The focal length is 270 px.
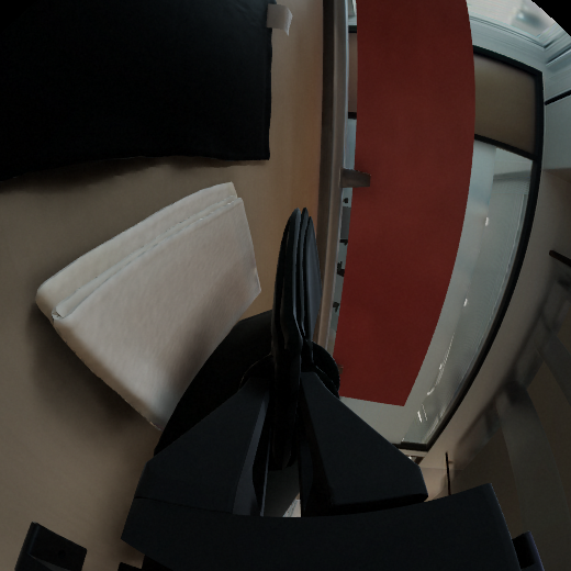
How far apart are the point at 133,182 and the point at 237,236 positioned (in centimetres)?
10.6

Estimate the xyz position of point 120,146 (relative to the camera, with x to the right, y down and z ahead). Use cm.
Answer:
(-7.5, -6.5, 9.7)

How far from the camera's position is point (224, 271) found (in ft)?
0.67

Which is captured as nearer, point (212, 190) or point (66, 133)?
point (66, 133)

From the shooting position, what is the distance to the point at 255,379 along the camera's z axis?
83mm

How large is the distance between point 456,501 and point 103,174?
16.2 cm

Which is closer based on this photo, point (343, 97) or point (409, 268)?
point (343, 97)

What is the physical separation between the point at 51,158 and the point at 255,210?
8.81 inches

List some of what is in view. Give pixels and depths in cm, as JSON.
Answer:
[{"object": "folded cream towel", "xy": [144, 337], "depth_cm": 12.2}]

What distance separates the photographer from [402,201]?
0.62m

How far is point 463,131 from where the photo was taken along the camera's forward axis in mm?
495

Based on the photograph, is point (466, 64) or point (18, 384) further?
point (466, 64)

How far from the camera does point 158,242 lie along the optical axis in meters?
0.14

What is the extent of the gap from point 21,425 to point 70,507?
0.06 m

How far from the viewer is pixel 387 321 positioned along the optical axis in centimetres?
76.6

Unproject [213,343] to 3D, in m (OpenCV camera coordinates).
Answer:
(-0.057, 0.045, 0.205)

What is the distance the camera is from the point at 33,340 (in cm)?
7.3

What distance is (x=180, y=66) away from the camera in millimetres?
118
